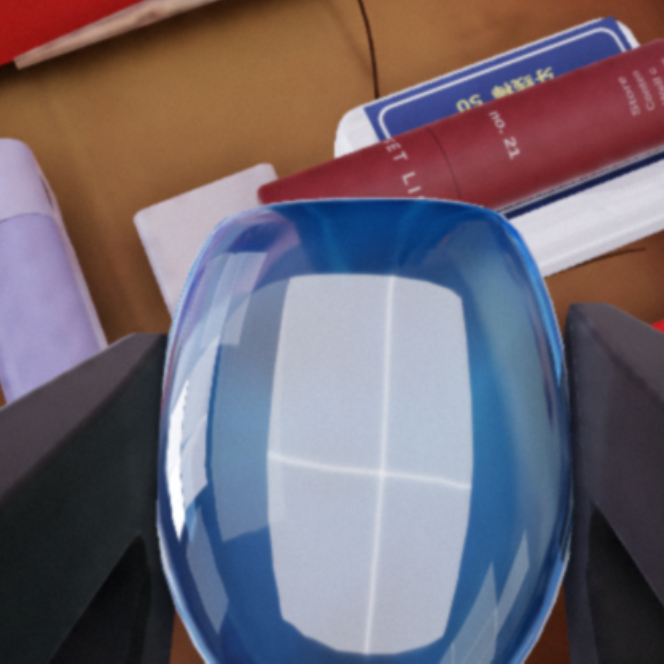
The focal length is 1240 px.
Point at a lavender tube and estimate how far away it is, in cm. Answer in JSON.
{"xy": [45, 280], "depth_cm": 25.1}
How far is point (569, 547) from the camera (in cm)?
8.1
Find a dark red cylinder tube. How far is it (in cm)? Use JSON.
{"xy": [537, 151], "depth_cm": 25.4}
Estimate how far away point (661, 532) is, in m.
0.058
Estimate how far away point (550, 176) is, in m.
0.258
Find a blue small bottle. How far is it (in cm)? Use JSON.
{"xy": [375, 526], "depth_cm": 7.7}
